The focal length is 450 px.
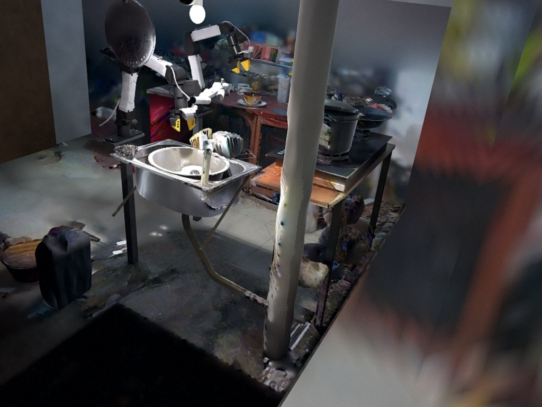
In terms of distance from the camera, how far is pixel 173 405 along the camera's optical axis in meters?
1.82

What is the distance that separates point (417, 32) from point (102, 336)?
272.0cm

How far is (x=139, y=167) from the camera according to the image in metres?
1.95

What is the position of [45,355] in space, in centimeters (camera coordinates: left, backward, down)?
(98.9, -199.0, 66.5)

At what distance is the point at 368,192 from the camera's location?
12.029 feet

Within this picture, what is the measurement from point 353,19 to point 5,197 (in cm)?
276.6

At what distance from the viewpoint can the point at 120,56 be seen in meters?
1.79

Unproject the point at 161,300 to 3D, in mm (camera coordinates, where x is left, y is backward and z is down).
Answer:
(573, -2369, 507)

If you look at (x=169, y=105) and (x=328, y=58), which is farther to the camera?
(x=169, y=105)

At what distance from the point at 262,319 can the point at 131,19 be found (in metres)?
1.49

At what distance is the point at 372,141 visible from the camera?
240.6 centimetres

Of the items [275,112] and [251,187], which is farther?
[251,187]

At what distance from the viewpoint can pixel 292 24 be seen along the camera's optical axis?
3396mm

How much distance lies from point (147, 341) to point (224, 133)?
3.419 ft

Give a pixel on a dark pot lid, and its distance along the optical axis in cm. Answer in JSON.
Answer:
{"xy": [328, 104], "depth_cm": 191.6}

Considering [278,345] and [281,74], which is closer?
[278,345]

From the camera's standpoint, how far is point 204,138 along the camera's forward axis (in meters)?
1.76

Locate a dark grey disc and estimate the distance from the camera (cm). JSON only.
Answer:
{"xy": [128, 46], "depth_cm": 175.3}

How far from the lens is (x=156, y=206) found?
326.4 centimetres
